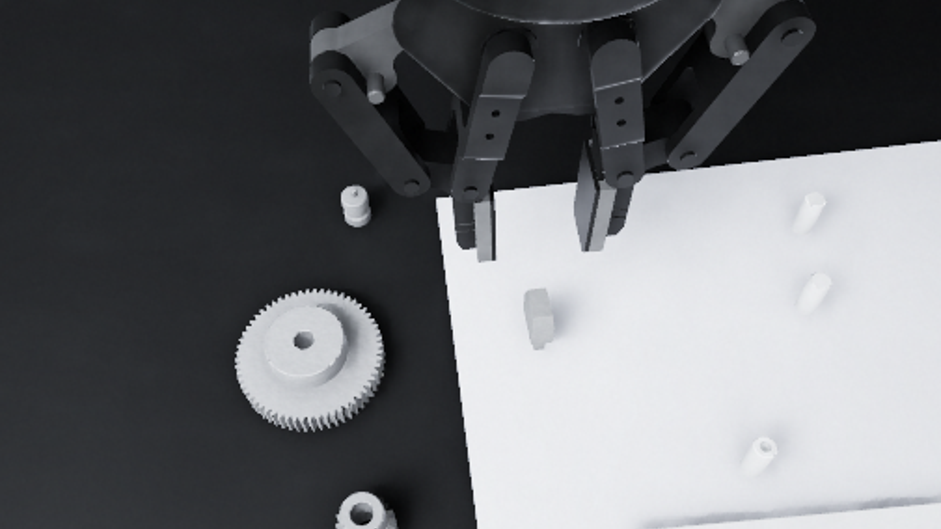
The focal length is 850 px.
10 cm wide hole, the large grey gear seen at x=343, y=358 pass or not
yes
